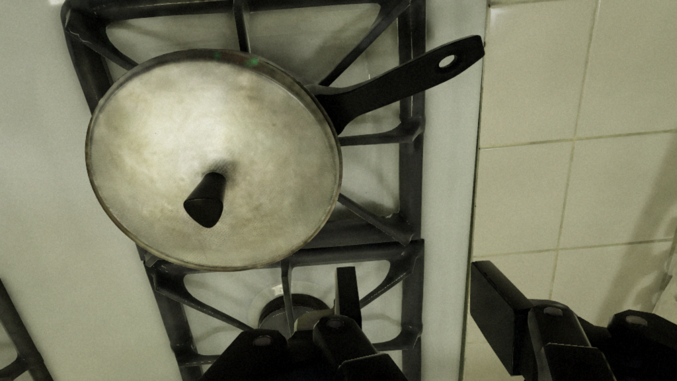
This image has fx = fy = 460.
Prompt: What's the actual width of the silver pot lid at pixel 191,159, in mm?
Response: My estimate is 151 mm.

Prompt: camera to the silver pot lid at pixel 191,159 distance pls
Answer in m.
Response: 0.280 m.

